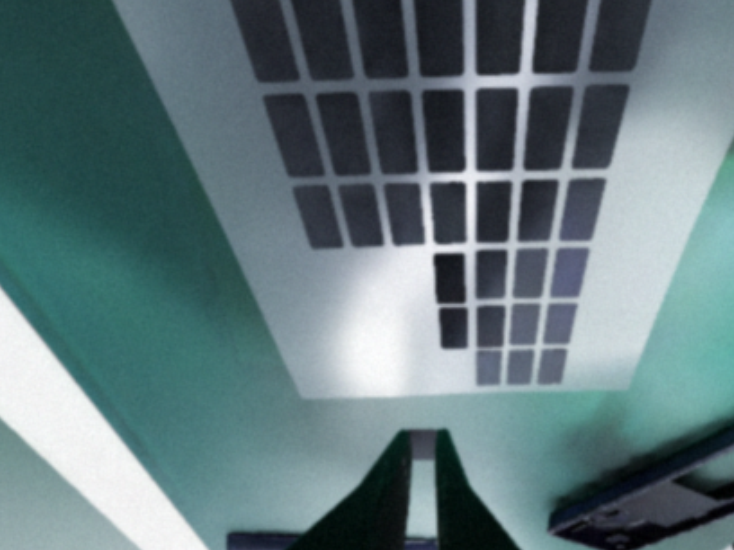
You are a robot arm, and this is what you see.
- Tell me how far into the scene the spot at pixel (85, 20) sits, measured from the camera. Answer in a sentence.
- It's about 9.4cm away.
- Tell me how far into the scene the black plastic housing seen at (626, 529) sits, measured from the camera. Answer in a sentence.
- It's about 20.0cm away.
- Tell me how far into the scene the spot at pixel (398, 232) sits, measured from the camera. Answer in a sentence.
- It's about 10.7cm away.
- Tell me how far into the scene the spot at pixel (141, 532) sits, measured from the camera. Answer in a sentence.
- It's about 26.6cm away.
